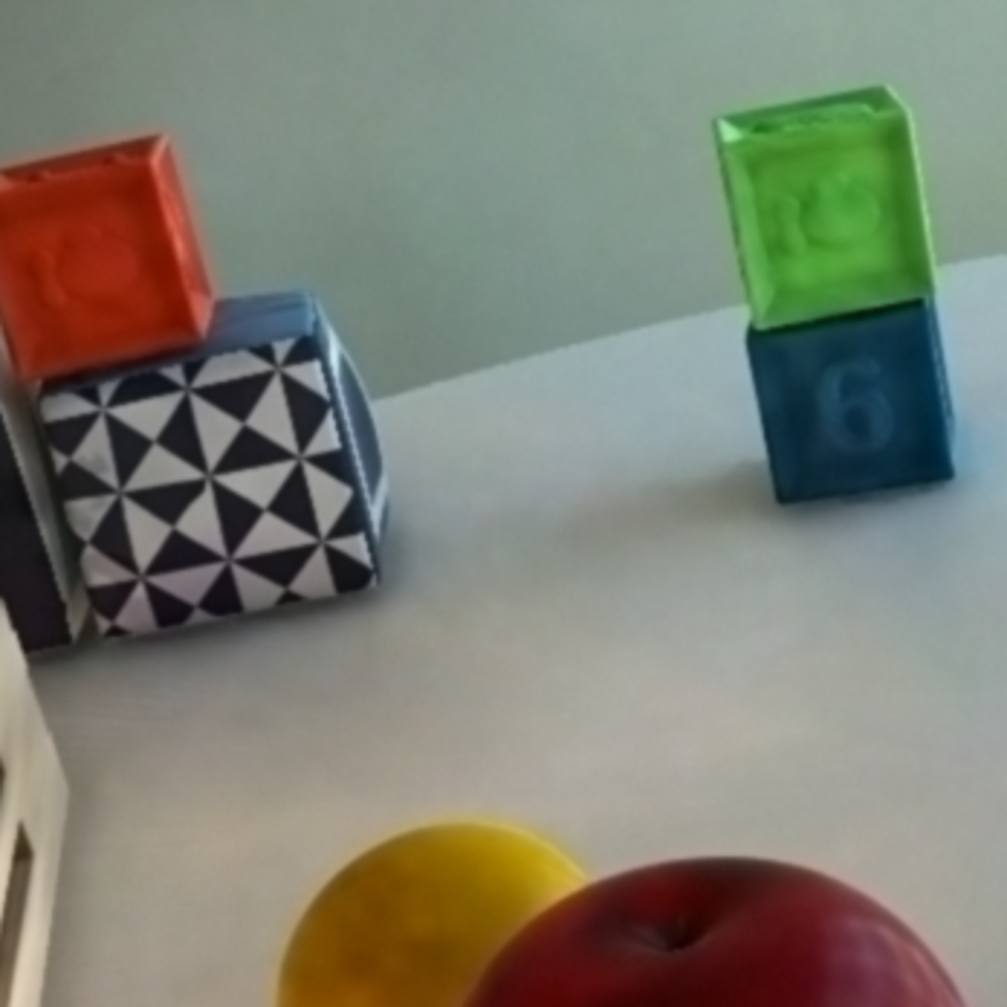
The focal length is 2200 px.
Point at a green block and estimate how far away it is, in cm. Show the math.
Position in the image: (797, 163)
Endpoints: (732, 224), (922, 188)
Size in the image = sqrt((922 - 732)^2 + (224 - 188)^2) = 193 px
Real size: about 5.4 cm
Depth = focal length * real size / size in the image = 2200 * 5.4 / 193 = 61.6 cm
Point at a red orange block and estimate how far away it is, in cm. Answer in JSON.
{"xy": [91, 302], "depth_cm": 62.5}
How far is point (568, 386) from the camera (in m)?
0.832
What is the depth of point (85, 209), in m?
0.616
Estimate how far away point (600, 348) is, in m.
0.876
